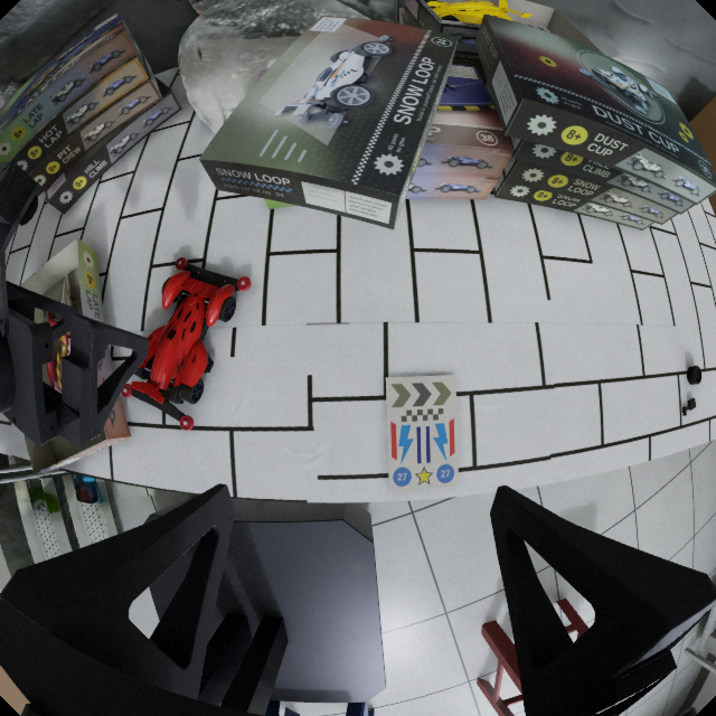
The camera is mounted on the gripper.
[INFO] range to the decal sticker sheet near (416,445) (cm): 27.9
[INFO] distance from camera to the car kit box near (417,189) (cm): 29.6
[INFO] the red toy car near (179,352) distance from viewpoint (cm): 26.9
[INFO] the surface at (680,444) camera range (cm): 27.4
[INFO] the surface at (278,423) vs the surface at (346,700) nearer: surface at (278,423)
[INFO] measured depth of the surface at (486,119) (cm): 23.5
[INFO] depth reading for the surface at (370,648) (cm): 61.7
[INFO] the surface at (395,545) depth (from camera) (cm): 89.3
